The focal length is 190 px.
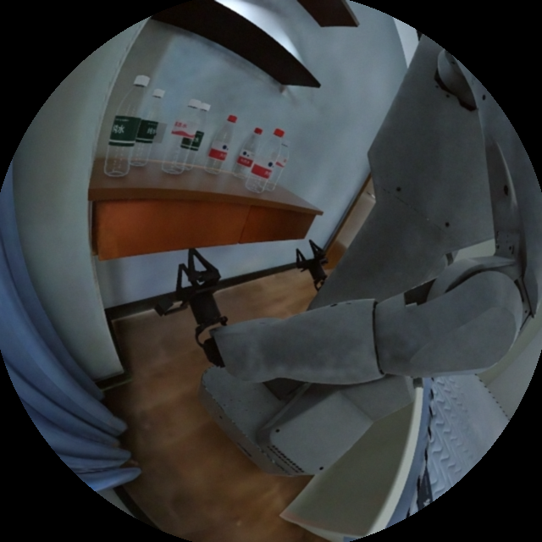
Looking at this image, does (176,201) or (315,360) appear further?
(176,201)

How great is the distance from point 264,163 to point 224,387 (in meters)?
0.732

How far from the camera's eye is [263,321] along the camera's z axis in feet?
1.047

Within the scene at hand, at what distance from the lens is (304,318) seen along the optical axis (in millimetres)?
232

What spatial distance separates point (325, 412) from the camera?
1.381ft

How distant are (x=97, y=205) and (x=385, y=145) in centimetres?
54.1

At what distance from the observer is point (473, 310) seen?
0.092 meters

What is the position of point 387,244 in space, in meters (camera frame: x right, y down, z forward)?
(0.203, -0.047, 0.296)

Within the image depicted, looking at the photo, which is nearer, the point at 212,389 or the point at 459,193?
the point at 459,193

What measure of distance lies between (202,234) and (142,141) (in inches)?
12.69

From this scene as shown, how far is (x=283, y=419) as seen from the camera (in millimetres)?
431

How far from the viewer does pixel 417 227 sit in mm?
256

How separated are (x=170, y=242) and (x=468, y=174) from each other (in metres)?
0.636

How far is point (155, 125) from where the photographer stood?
0.351 m

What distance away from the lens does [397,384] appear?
1.123 feet

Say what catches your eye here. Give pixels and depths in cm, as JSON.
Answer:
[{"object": "red cap water bottle", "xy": [223, 146], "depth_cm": 55.2}, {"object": "clear water bottle", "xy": [269, 162], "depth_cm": 53.5}]

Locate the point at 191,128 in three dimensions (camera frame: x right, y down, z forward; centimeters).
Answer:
(-20.2, -36.3, 37.3)

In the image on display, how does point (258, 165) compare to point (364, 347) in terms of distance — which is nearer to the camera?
point (364, 347)
